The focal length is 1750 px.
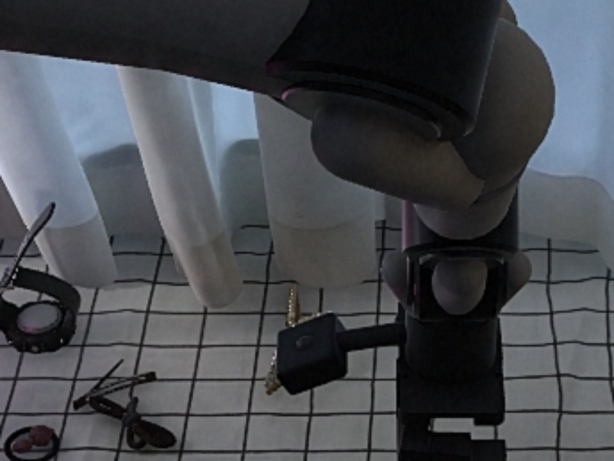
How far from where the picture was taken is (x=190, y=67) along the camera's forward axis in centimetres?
68.1

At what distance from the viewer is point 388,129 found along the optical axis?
671 mm

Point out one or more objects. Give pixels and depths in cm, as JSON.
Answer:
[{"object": "black wristwatch", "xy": [52, 326], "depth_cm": 140.9}, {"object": "dark bow hair accessory", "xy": [134, 426], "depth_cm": 132.0}]

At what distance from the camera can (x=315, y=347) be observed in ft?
3.56

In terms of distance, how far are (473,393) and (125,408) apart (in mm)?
368

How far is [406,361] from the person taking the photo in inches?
43.01

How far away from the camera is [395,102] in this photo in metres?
0.66

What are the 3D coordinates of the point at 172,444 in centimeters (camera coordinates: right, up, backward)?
(-10.0, -15.9, -130.9)

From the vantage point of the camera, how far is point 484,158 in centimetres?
72.4

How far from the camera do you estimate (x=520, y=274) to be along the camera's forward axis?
999 millimetres

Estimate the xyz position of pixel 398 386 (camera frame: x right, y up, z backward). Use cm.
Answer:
(5.7, -9.7, -108.5)

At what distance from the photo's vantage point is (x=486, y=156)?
0.72m
